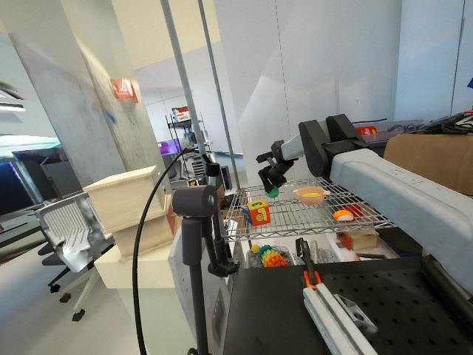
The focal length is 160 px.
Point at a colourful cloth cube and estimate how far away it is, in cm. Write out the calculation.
Pixel: (256, 214)
Edge pixels: (253, 201), (259, 225)
Size in pixels = √((259 - 253)² + (225 - 201)²) = 25 px
Real size ≈ 10.1 cm
Depth = focal length · real size / size in pixels = 160 · 10.1 / 25 = 64.6 cm
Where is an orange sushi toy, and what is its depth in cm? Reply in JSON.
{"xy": [344, 216], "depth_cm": 55.9}
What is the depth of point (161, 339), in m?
0.517
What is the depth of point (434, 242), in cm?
15.8
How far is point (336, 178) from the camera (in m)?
0.279
